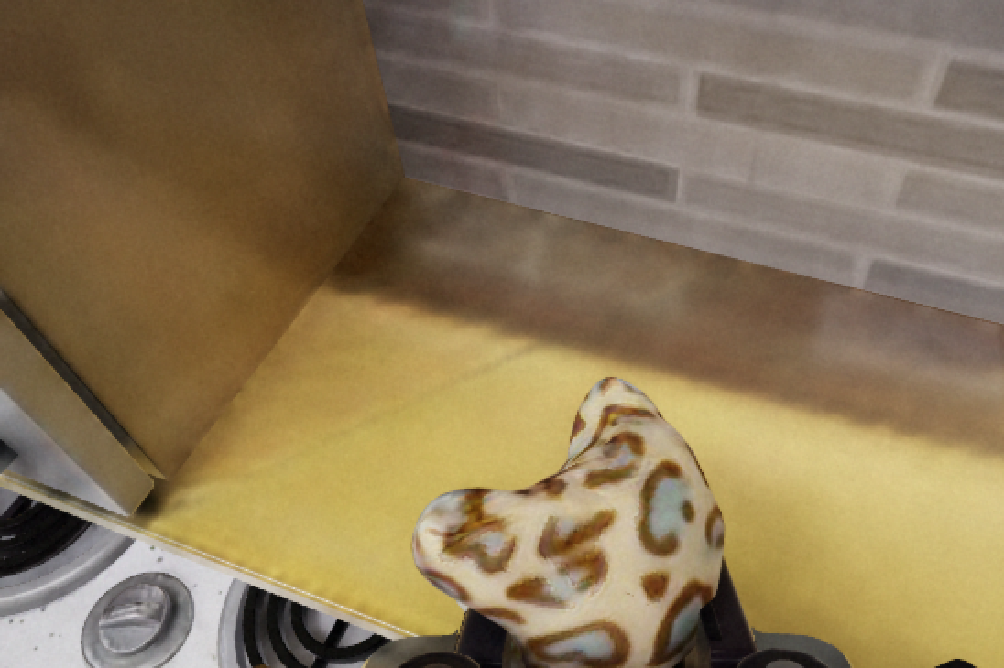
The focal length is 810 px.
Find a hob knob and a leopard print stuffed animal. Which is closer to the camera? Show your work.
Hob knob: at (118, 634), depth ≈ 40.0 cm
Leopard print stuffed animal: at (601, 639), depth ≈ 10.4 cm
Compare the depths: 10.4 < 40.0
Closer: leopard print stuffed animal
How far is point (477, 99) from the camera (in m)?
0.238
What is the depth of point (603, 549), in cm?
10.5
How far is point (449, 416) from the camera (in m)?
0.211
